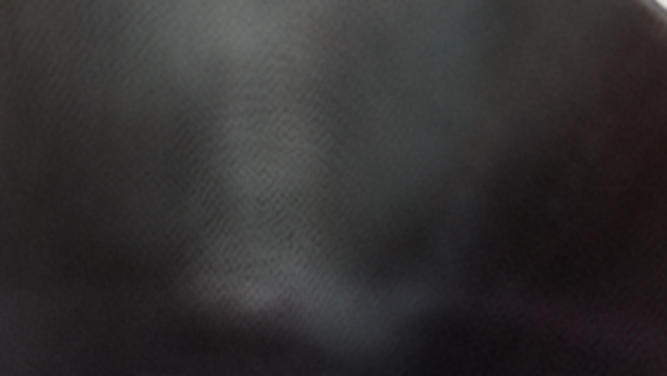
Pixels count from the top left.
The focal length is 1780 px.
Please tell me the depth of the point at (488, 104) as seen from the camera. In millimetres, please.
approximately 284 millimetres
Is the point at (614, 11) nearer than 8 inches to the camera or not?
nope
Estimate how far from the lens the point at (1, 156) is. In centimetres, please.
approximately 28.1 centimetres
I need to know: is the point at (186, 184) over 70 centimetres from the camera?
nope
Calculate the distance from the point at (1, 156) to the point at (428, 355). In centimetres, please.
approximately 7.8 centimetres
